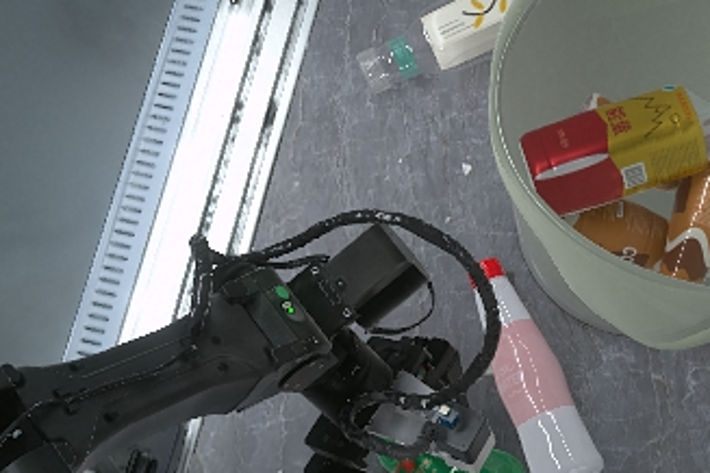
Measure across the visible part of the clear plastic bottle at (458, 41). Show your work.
True size ≈ 6.7 cm
Edges: (438, 2), (471, 67)
Size in the image = sqrt((471 - 438)^2 + (67 - 2)^2) = 73 px
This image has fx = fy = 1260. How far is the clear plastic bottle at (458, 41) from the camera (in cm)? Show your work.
Distance from the camera = focal length * true size / size in the image = 1260 * 6.7 / 73 = 115.6 cm
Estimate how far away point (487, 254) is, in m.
1.098
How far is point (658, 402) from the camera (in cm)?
106.0
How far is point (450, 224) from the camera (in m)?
1.106
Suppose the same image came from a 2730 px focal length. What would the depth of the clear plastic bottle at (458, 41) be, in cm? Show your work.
Distance from the camera = focal length * true size / size in the image = 2730 * 6.7 / 73 = 250.6 cm
